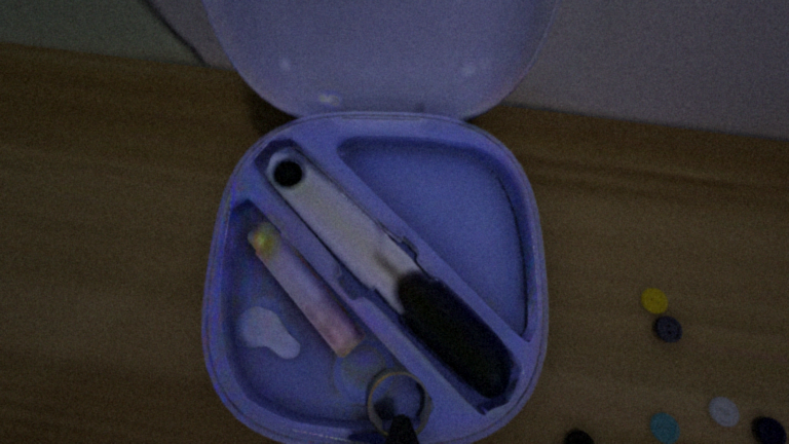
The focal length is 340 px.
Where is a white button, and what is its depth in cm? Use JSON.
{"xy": [720, 409], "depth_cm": 14.2}
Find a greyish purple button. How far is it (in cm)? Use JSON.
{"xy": [672, 332], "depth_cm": 14.9}
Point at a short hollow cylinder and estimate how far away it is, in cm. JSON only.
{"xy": [423, 417], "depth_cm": 10.6}
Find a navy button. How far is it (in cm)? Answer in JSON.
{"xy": [763, 431], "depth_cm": 13.9}
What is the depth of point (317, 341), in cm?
11.9
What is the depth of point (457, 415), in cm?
10.5
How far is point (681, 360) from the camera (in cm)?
14.9
